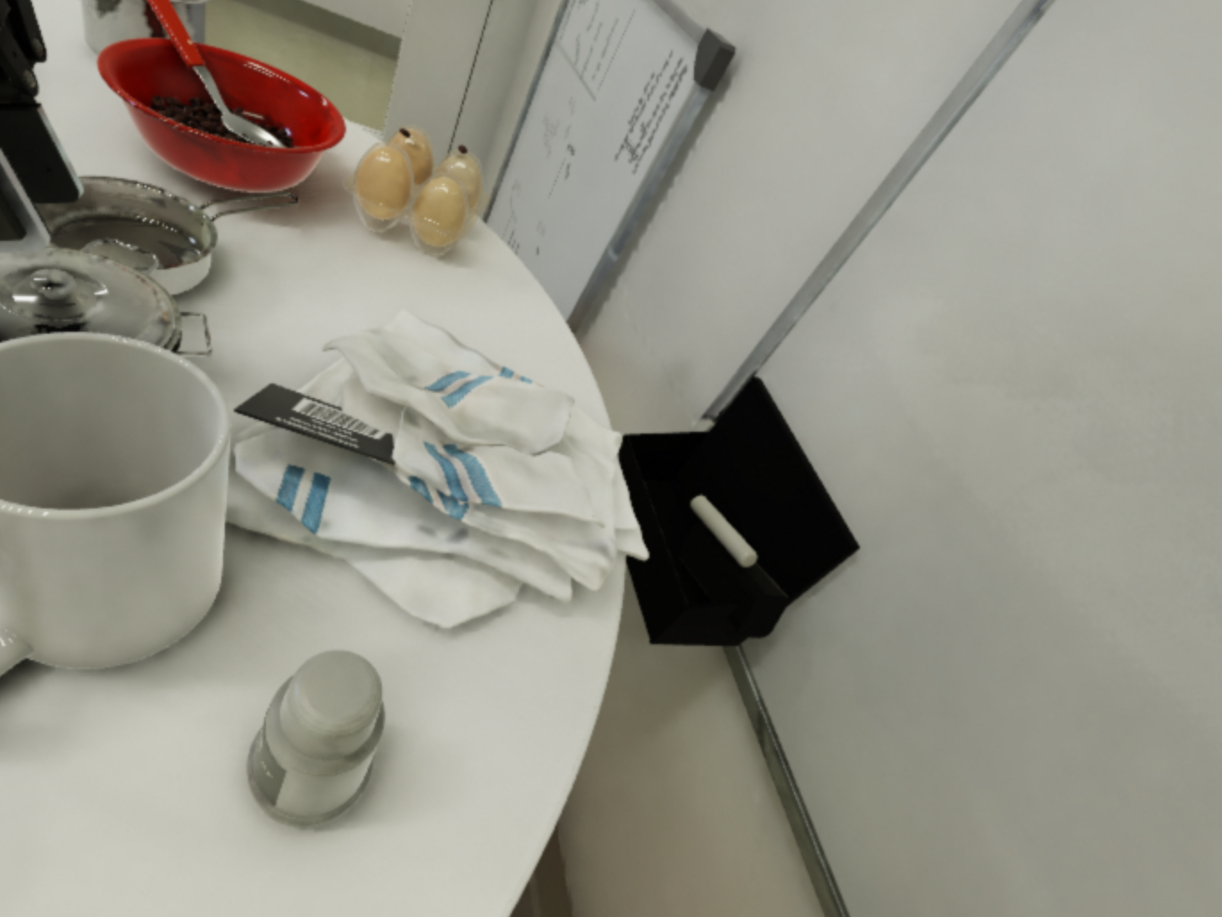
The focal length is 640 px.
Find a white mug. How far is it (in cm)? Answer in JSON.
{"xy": [102, 564], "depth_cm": 19.7}
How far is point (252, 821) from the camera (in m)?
0.228
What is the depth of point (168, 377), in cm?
23.6
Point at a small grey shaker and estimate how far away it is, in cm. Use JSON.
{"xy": [289, 789], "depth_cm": 21.2}
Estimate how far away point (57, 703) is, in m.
0.230
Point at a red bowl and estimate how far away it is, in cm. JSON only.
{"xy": [125, 72], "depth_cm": 46.1}
